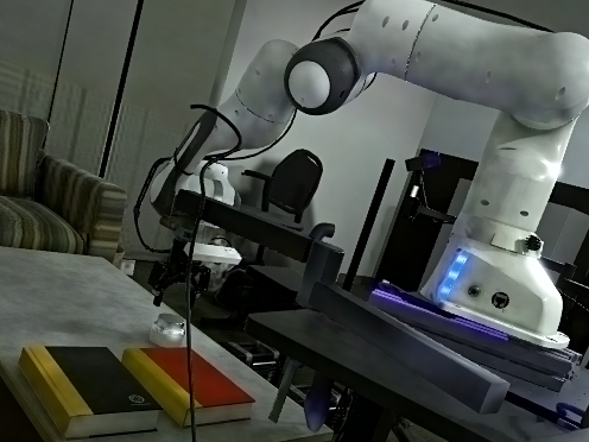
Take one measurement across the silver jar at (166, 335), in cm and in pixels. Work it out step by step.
True size ≈ 7.7 cm
Edges: (151, 331), (182, 340)
Size in the image = √((182 - 151)² + (340 - 331)²) = 32 px
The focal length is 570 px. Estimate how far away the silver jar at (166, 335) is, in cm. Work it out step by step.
Depth = focal length × true size / size in the image = 570 × 7.7 / 32 = 137.2 cm
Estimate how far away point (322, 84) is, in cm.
84.4
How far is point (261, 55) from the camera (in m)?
0.937
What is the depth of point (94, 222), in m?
2.249
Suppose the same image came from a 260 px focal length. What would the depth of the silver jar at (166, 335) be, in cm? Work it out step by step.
Depth = focal length × true size / size in the image = 260 × 7.7 / 32 = 62.6 cm
